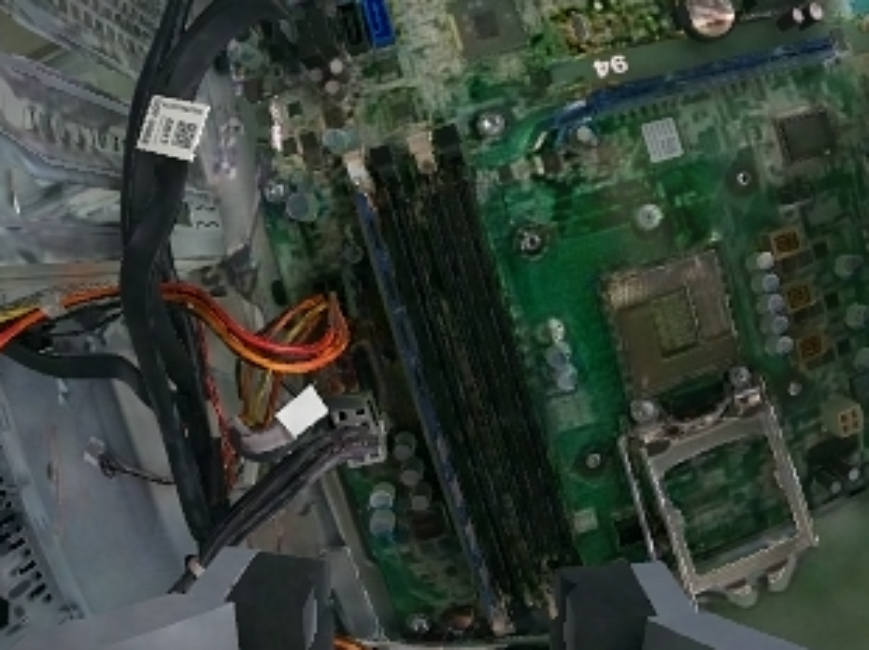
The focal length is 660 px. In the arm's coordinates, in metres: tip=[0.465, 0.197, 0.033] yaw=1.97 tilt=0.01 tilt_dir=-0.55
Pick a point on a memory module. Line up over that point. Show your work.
Memory module: pixel (385, 289)
Spot straight below the gripper: (456, 408)
Offset right in the picture ~ -0.020 m
Offset up in the picture ~ 0.038 m
Picture right, in the arm's axes = (cos(yaw), sin(yaw)) = (cos(1.97), sin(1.97)) = (-0.389, 0.921)
Picture up, in the arm's axes = (-sin(yaw), cos(yaw)) = (-0.921, -0.389)
Move = offset right * picture right + offset up * picture up = -0.020 * (-0.389, 0.921) + 0.038 * (-0.921, -0.389) = (-0.027, -0.033) m
Goal = tip + move = (0.465, 0.197) + (-0.027, -0.033) = (0.438, 0.164) m
Length of the move = sqrt((-0.027)**2 + (-0.033)**2) = 0.043 m
Already lined up (within 0.02 m)? 0.043 >= 0.02, so no
